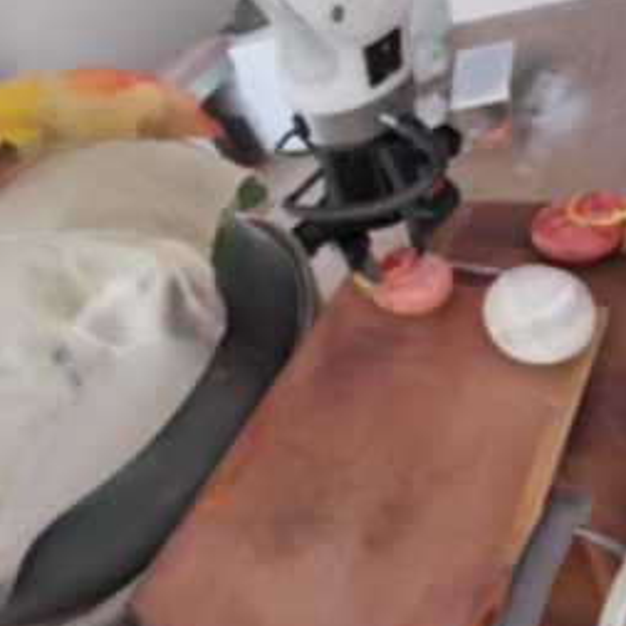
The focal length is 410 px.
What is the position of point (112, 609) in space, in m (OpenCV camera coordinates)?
(-0.176, 0.276, 0.369)

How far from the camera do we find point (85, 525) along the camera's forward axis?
36.6cm

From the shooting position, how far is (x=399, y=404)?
343 millimetres

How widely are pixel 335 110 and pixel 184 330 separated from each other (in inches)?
8.31

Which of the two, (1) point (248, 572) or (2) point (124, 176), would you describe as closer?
(1) point (248, 572)

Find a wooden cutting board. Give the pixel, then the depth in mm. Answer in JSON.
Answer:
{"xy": [313, 562], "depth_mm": 291}

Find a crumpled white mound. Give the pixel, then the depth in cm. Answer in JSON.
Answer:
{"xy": [45, 327], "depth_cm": 33.5}

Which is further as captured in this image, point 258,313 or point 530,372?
point 258,313

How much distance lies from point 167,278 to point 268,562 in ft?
0.784

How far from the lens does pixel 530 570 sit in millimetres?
172

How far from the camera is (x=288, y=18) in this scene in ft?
0.817

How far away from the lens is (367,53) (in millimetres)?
197

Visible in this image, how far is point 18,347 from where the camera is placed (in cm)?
33.2

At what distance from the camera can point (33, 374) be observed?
32.5 centimetres

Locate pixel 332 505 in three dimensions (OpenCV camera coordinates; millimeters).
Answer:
(21, 159, 312)

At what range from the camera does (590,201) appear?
361mm

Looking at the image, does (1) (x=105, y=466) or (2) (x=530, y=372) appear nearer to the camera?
(2) (x=530, y=372)

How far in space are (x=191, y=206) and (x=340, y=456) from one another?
0.888 ft

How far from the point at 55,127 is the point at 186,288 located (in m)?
0.265
